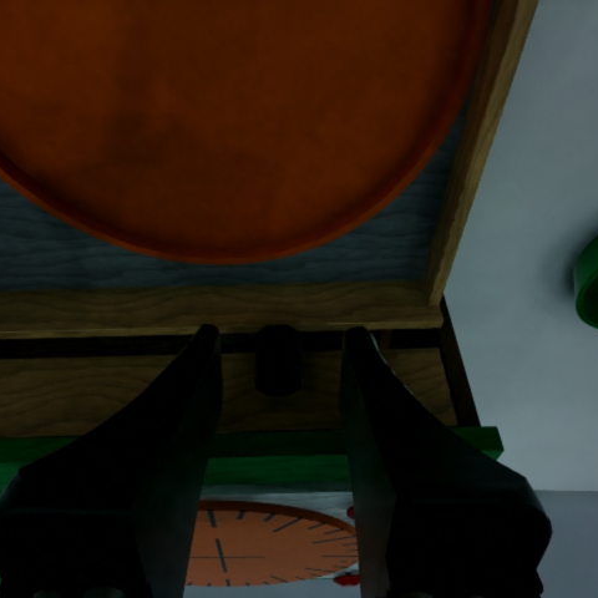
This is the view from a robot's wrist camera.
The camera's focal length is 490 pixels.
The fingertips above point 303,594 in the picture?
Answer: Yes.
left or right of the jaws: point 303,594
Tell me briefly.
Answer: Right.
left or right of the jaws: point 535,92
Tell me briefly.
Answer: Right.
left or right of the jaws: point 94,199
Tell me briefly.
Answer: Left.
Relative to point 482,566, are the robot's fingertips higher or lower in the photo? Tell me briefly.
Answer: In the photo, the robot's fingertips appear higher than point 482,566.
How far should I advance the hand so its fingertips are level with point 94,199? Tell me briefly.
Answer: Approximately 3.8 centimeters.
